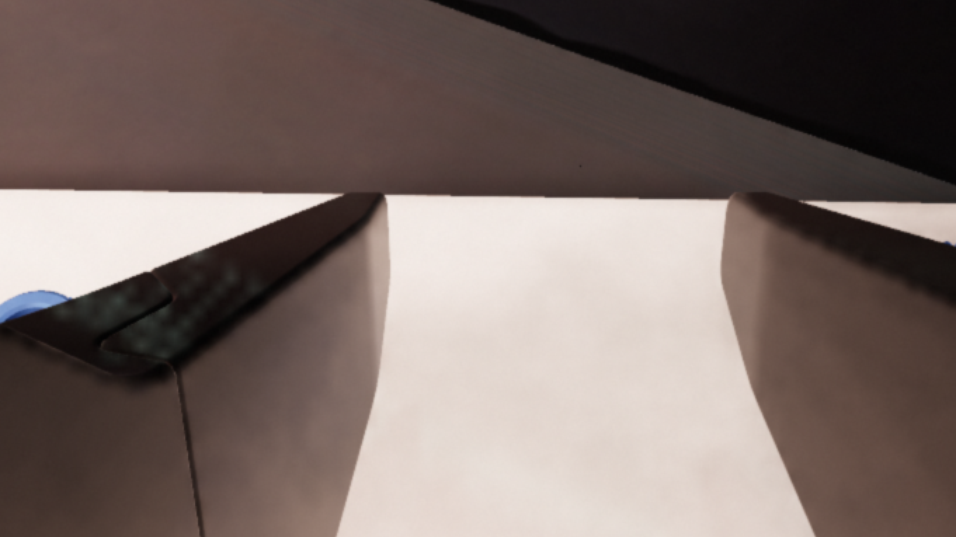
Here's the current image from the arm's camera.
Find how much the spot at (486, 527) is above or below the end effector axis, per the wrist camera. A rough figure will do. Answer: Down by 5 cm
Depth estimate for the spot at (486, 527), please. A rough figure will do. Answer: 13 cm
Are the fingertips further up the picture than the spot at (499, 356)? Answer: Yes
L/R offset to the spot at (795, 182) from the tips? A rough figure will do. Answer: Right by 5 cm
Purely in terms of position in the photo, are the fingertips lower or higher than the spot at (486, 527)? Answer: Higher
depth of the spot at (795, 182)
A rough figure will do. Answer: 17 cm
